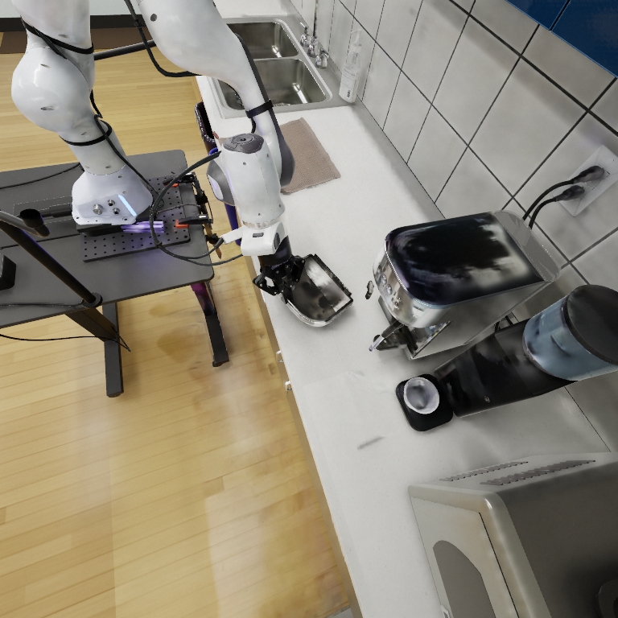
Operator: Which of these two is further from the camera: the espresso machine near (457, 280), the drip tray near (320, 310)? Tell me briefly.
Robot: The farther one is the drip tray.
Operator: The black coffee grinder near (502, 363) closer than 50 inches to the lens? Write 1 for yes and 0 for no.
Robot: 1
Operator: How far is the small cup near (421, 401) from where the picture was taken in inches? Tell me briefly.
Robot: 26.2 inches from the camera.
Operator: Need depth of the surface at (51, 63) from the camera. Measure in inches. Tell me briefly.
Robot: The camera is 22.6 inches from the surface at (51, 63).
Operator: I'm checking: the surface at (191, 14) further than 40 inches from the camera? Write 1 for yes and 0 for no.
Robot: 0
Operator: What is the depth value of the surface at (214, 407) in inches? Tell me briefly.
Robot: 56.4 inches, roughly.
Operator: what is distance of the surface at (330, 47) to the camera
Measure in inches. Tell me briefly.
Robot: Depth: 54.3 inches.
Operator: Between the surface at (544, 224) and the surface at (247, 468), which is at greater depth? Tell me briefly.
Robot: That's the surface at (247, 468).
